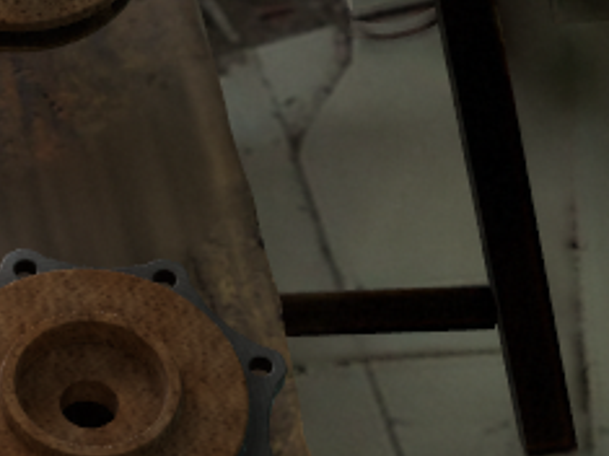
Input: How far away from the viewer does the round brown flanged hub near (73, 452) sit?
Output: 2.5 m
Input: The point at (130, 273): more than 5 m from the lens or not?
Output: No
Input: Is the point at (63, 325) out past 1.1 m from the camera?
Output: Yes
